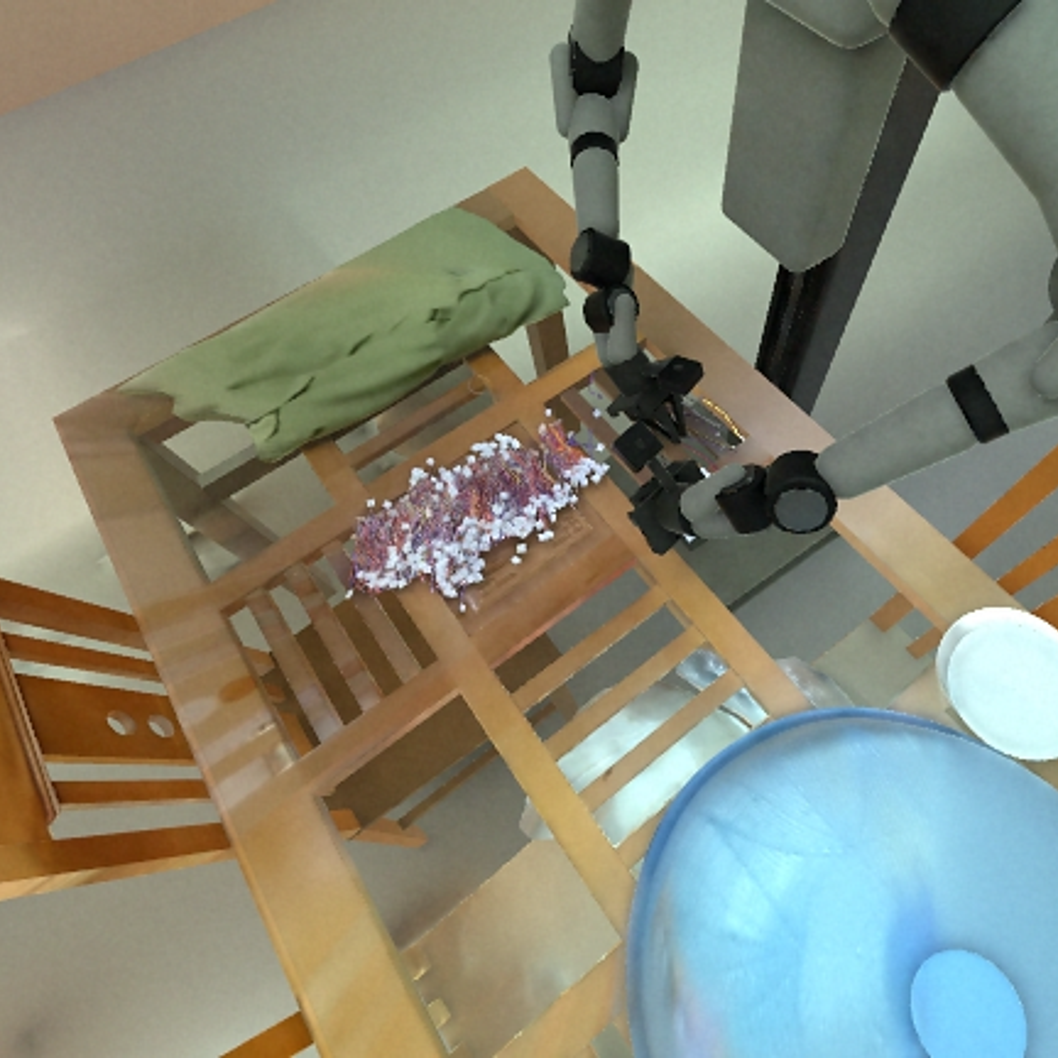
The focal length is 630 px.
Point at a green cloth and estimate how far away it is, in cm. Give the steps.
Position in the image: (390, 295)
Edges: (206, 420), (526, 247)
Span in pixels = √((526 − 206)² + (420 − 247)²) = 364 px
Actual span ≈ 56.4 cm
Depth = focal length × actual span ÷ span in pixels = 630 × 56.4 ÷ 364 = 97.6 cm
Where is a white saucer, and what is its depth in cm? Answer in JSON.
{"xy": [1012, 674], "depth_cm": 70.8}
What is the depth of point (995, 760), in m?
0.611
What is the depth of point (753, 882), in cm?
55.4
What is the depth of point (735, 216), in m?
0.862
